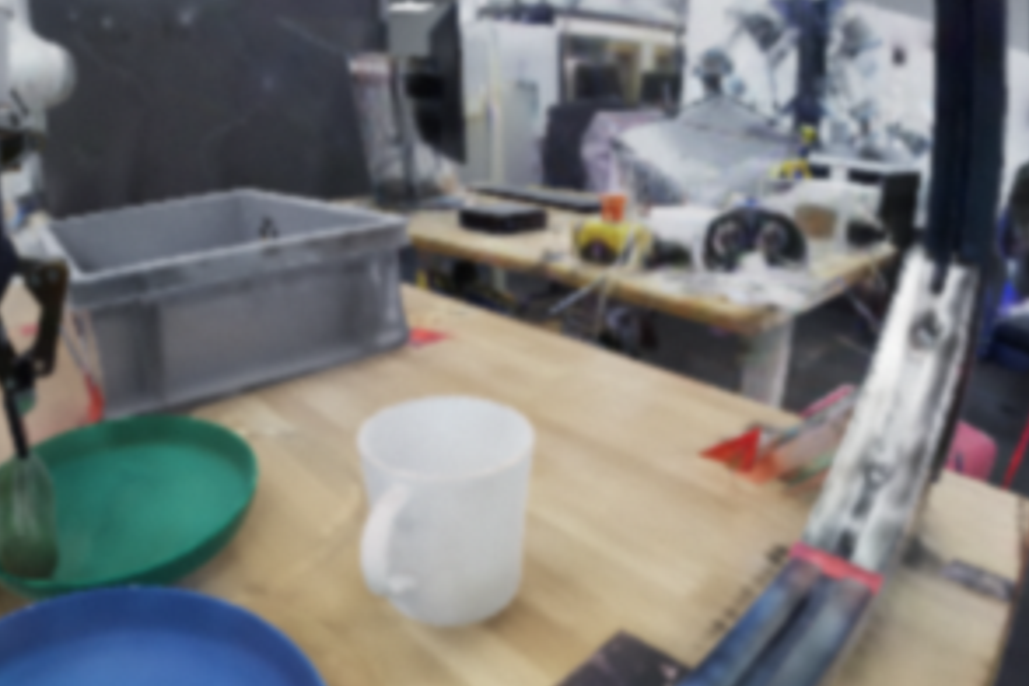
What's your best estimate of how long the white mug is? 4.1 inches
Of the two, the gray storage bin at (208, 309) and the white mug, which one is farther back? The gray storage bin
